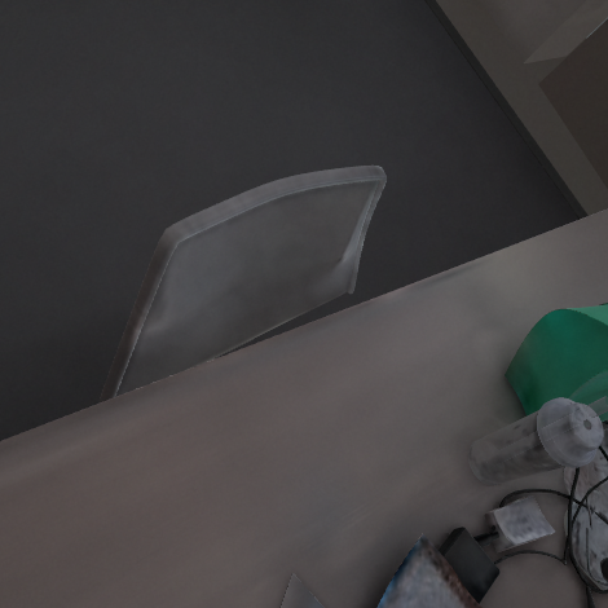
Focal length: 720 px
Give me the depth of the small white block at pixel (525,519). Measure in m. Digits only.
1.089
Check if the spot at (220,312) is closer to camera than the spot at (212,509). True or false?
false
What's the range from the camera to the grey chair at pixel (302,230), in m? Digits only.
1.074
